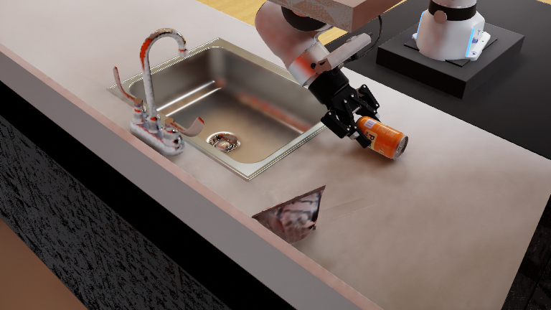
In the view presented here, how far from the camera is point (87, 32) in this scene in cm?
154.8

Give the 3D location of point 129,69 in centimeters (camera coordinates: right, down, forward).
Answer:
(-36.4, -21.2, 139.3)

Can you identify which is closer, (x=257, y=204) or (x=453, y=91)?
(x=257, y=204)

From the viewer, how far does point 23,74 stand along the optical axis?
1.214 meters

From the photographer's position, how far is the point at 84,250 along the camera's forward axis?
1.550m

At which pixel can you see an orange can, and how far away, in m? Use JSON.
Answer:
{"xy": [374, 128], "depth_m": 1.107}

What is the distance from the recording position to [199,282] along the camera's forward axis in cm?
107.1

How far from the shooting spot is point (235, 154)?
4.317ft

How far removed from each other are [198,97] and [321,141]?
46.2 cm

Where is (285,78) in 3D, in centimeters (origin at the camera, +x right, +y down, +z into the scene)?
(2.4, -18.7, 136.5)

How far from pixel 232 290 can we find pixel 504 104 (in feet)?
2.655

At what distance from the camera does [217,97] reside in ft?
4.924

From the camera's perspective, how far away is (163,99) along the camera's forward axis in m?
1.441

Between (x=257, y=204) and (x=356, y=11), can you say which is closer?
(x=356, y=11)

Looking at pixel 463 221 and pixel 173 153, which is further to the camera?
pixel 173 153

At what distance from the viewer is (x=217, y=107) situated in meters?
1.466

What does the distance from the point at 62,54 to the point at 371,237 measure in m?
0.963

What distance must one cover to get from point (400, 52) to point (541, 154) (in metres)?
0.445
